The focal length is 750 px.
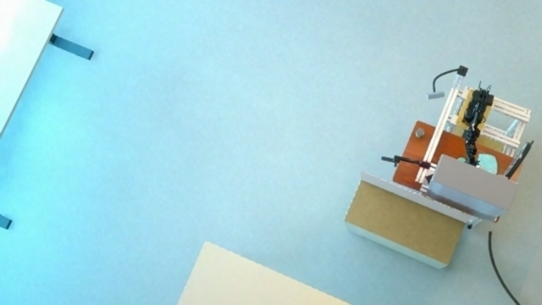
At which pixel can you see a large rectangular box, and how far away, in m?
[390, 226], 4.239 m

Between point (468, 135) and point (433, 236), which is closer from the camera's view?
point (468, 135)

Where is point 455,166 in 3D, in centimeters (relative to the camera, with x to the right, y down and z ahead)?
(88.9, 6.7, 362.4)

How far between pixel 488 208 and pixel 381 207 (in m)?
0.712

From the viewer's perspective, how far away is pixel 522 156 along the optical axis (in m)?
3.732

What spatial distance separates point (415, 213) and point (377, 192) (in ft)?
0.799

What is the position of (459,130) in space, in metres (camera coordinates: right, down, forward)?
(1.189, -0.136, 4.742)

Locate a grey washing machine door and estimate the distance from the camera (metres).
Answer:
(517,162), 3.730 metres

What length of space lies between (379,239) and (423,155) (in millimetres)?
626

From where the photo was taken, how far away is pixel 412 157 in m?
4.146

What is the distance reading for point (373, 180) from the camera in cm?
414.6

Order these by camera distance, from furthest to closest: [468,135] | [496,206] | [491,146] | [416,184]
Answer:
[491,146]
[416,184]
[468,135]
[496,206]

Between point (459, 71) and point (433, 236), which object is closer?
point (459, 71)

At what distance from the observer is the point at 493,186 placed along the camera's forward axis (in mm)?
3582

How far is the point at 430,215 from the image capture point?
4.221 m

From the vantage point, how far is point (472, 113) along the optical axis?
12.934ft

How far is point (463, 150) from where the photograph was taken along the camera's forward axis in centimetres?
411.6

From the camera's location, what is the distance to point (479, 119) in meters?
3.975

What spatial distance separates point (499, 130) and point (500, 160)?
0.693m
